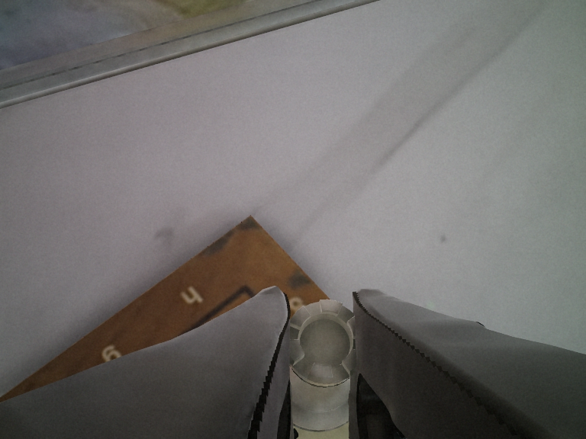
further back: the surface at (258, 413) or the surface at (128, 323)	the surface at (128, 323)
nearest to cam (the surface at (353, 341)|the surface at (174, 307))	the surface at (353, 341)
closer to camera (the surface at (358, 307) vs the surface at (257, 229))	the surface at (358, 307)
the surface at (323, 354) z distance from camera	7.1cm
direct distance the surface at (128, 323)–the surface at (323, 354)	8.6cm
